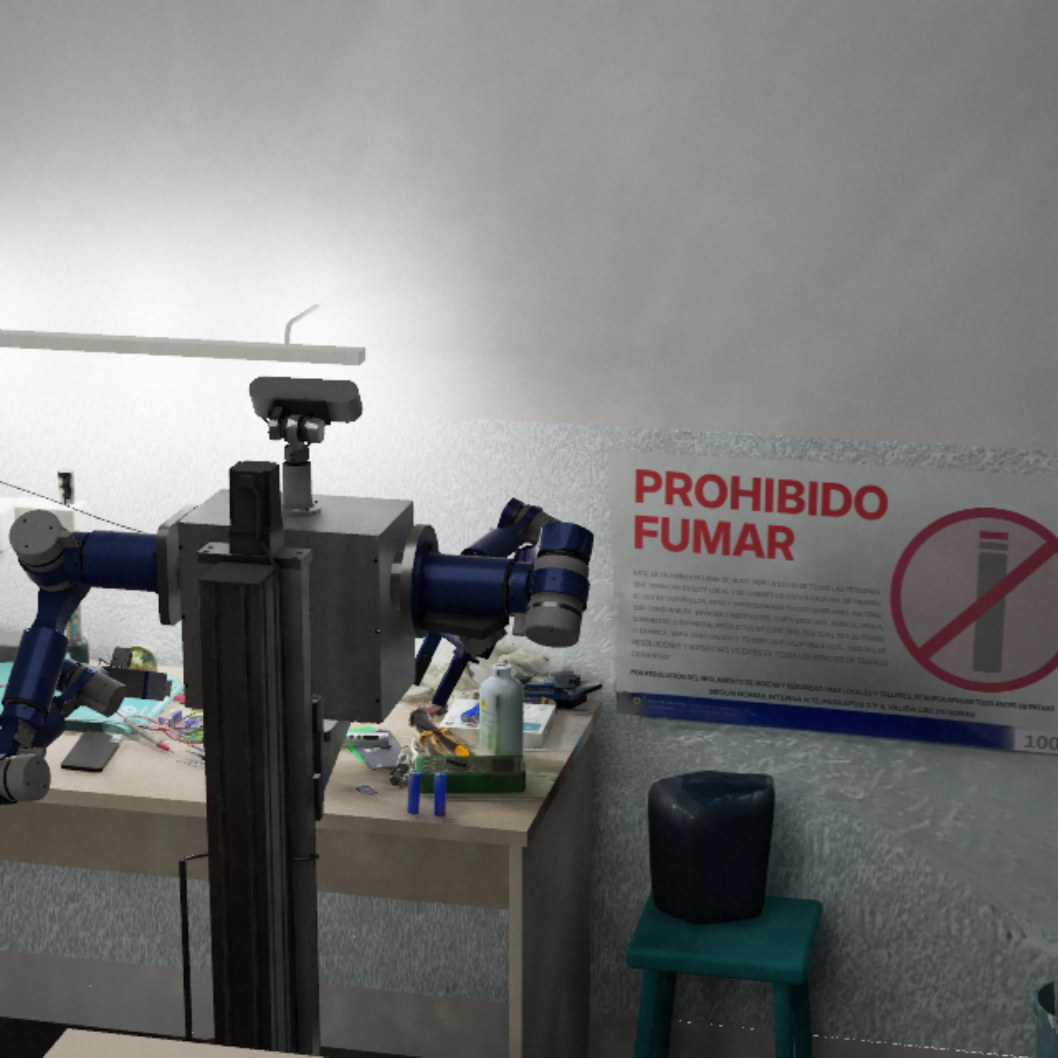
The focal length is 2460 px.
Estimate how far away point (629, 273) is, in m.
4.021
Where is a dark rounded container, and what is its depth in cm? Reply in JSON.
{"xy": [714, 825], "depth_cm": 405.5}
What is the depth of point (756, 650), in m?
4.149
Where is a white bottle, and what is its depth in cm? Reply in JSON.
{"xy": [505, 736], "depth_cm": 391.2}
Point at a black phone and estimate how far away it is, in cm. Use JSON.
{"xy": [90, 752], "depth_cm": 395.3}
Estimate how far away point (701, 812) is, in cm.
404.5
